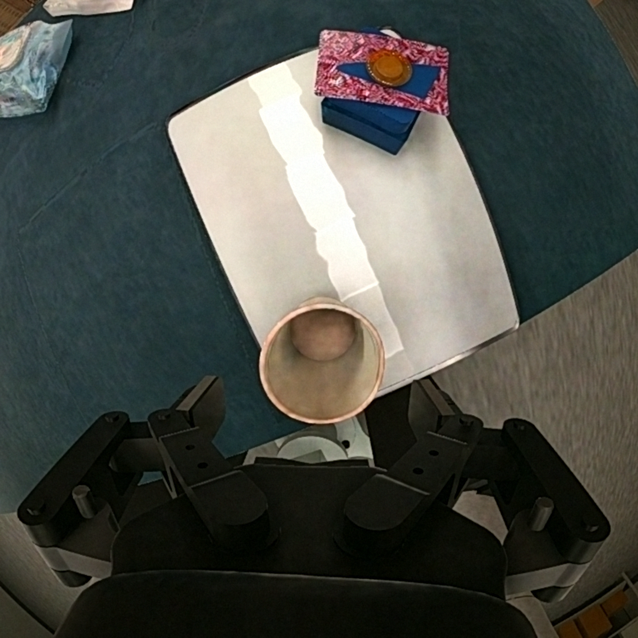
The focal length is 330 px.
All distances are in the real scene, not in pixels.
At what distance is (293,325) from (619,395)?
5.339 feet

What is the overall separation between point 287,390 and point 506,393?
3.636 ft

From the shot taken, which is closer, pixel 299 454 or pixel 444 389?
pixel 299 454

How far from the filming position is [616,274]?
92.7 centimetres

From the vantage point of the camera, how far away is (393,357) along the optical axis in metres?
0.270

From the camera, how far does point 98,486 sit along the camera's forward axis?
6.9 centimetres

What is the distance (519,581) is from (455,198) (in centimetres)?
25.9

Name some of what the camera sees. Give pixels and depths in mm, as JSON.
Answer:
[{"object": "paper cup", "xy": [333, 378], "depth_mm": 237}, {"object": "pink patterned card", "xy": [336, 41], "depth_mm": 163}, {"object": "blue block", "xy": [398, 123], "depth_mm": 180}]

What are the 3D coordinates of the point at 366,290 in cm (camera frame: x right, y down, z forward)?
(3.8, -2.3, 26.0)

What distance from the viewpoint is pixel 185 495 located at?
6.5 cm

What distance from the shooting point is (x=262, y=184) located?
24.5cm

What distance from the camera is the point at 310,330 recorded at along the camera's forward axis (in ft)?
0.858

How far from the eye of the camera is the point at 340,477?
75 mm

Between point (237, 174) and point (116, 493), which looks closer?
point (116, 493)

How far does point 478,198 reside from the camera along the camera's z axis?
0.787 ft

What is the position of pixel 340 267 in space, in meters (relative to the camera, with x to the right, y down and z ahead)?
(0.017, -0.041, 0.256)

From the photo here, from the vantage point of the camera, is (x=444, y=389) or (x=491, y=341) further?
(x=444, y=389)

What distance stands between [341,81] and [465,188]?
0.437ft
